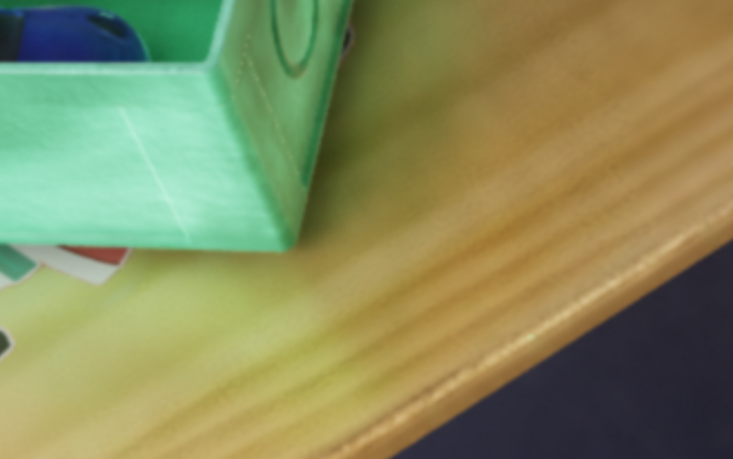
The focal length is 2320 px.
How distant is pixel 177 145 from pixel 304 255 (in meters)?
0.039

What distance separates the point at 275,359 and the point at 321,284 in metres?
0.017

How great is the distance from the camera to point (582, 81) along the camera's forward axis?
0.423 meters

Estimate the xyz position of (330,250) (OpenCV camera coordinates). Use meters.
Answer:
(-0.006, 0.004, 0.417)

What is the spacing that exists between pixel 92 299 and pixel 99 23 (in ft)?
0.175

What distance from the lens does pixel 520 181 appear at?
1.360 ft

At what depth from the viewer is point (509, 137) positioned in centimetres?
42.0

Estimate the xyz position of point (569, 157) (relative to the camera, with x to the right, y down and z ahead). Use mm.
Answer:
(36, -13, 415)

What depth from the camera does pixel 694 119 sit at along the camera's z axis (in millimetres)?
412

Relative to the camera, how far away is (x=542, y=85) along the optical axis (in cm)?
42.5

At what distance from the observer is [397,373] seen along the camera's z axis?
39.9 cm

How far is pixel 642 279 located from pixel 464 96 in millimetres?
51

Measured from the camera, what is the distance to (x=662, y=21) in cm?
42.6

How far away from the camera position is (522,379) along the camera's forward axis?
1.007 metres

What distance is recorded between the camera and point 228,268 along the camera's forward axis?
421mm

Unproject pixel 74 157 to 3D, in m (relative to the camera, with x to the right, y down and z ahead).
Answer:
(-0.051, -0.013, 0.403)
